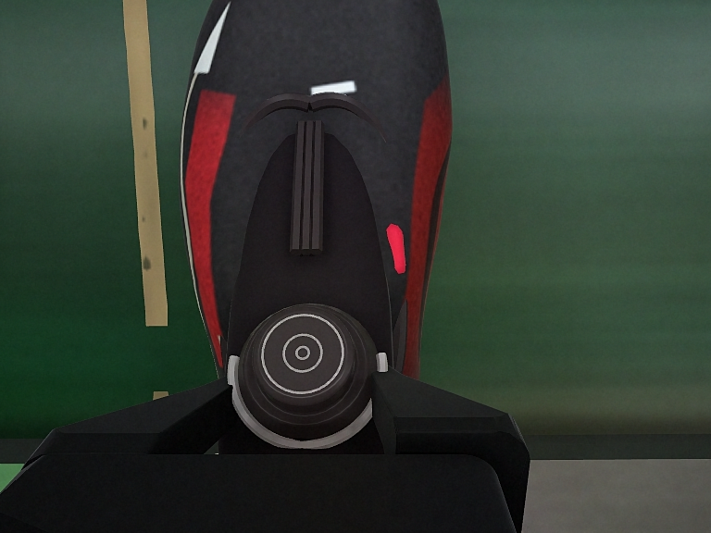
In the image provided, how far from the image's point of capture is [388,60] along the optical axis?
0.176 meters

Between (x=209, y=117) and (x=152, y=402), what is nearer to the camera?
(x=152, y=402)

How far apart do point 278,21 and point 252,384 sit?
0.108 meters

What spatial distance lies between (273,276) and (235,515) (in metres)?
0.078

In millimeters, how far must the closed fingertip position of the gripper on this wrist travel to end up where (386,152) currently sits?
71

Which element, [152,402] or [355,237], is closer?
[152,402]

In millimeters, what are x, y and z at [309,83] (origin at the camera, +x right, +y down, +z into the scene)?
(-14, -55, 174)

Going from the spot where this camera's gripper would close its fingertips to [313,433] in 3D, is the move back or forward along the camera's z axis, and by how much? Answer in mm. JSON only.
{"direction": "back", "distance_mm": 40}

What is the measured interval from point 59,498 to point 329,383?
5.4 cm

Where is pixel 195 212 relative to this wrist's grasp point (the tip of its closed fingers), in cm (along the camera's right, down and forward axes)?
(-3.6, -4.9, 1.0)

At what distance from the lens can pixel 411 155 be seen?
177 mm

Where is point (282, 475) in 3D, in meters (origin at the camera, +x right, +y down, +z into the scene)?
(-0.010, 0.030, 0.083)

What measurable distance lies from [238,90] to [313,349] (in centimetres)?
9.2

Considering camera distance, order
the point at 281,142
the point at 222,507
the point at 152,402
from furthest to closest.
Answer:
the point at 281,142 > the point at 152,402 > the point at 222,507

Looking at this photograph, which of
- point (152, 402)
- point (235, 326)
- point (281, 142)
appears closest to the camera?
point (152, 402)

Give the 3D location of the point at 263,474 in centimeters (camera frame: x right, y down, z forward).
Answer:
(-1.3, 3.0, 8.3)

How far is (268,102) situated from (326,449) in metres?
0.102

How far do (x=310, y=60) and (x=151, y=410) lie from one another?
0.113 meters

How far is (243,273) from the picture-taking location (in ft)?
0.514

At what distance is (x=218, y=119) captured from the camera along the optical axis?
0.178m

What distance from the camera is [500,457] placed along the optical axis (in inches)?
3.43

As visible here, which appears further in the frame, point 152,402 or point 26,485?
point 152,402

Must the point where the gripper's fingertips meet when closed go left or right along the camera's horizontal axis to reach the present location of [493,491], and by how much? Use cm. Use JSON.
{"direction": "right", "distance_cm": 3.1}

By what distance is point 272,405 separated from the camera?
0.415 feet

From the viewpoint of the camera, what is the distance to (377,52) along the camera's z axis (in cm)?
17.5

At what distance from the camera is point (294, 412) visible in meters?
0.125

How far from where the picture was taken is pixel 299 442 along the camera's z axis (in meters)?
0.126
